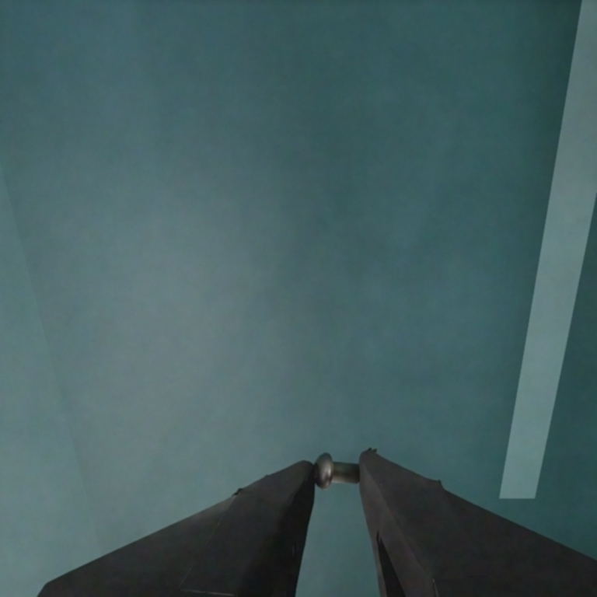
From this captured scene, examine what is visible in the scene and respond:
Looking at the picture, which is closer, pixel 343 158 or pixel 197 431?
pixel 343 158

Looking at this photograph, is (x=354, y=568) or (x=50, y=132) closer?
(x=50, y=132)

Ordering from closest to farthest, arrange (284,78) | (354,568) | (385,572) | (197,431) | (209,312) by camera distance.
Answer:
(385,572) → (284,78) → (209,312) → (197,431) → (354,568)

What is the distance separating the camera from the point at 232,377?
7.93 inches

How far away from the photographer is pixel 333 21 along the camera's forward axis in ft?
0.500

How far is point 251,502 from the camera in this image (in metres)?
0.117

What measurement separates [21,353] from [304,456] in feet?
0.310

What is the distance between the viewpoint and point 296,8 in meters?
0.151

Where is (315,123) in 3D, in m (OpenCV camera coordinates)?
(0.004, -0.043, 0.164)

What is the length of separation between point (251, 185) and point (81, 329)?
0.069 metres

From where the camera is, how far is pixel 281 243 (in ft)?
0.589

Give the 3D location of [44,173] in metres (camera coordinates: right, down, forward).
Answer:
(-0.066, -0.033, 0.172)

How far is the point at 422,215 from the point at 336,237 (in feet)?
0.078

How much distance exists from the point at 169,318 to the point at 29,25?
0.083 m

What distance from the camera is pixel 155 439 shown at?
0.214 meters

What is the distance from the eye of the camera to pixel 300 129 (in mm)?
164

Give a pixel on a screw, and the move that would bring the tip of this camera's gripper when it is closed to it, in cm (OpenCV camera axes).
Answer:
[336,473], offset (0.0, -0.1, -0.4)

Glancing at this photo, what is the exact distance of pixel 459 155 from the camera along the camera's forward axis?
0.166 metres
